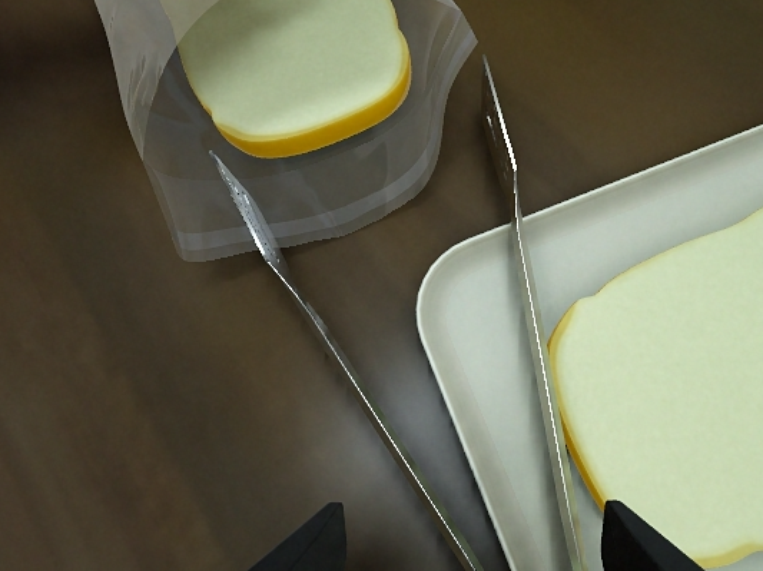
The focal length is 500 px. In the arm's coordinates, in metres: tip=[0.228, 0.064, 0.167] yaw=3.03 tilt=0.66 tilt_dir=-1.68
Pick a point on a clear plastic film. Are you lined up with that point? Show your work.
Clear plastic film: pixel (398, 189)
Going straight down, the gripper lands at: (472, 498)
Gap right in the image ≈ -0.035 m
Gap up in the image ≈ 0.129 m
Image right, in the arm's axes = (cos(yaw), sin(yaw)) = (cos(3.03), sin(3.03)) = (-0.994, 0.111)
Image up, in the arm's axes = (-sin(yaw), cos(yaw)) = (-0.111, -0.994)
Move = gap right · image right + gap up · image up = -0.035 · (-0.994, 0.111) + 0.129 · (-0.111, -0.994) = (0.020, -0.132) m
Target = tip + move = (0.228, 0.064) + (0.020, -0.132) = (0.248, -0.068) m
Length of the move = √(0.020² + (-0.132)²) = 0.134 m
Lined up (within 0.02 m)? 0.134 ≥ 0.02, so no
